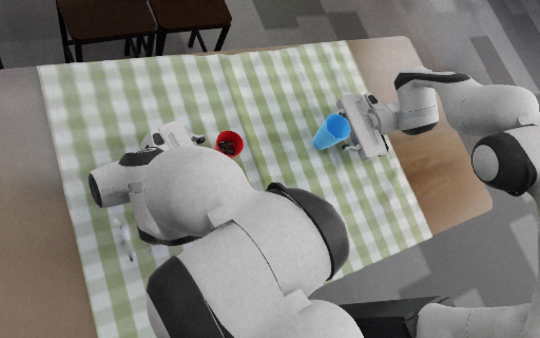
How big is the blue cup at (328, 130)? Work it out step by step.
Actual size: about 11.4 cm
Opposite edges: (312, 139), (347, 122)
Size in the image = sqrt((347 - 312)^2 + (139 - 122)^2) = 39 px
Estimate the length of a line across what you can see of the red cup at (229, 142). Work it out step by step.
Actual size: about 6.9 cm
Opposite edges: (217, 136), (242, 150)
Size in the image = sqrt((242 - 217)^2 + (150 - 136)^2) = 29 px
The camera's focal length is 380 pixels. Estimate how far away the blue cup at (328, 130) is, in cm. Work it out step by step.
Depth = focal length * actual size / size in the image = 380 * 11.4 / 39 = 111.1 cm
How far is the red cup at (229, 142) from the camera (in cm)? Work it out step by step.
Depth = focal length * actual size / size in the image = 380 * 6.9 / 29 = 90.4 cm
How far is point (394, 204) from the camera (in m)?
1.141
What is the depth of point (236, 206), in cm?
40.0
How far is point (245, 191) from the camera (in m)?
0.413
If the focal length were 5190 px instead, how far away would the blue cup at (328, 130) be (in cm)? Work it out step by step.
Depth = focal length * actual size / size in the image = 5190 * 11.4 / 39 = 1517.1 cm
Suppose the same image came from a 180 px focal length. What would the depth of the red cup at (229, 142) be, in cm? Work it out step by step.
Depth = focal length * actual size / size in the image = 180 * 6.9 / 29 = 42.8 cm
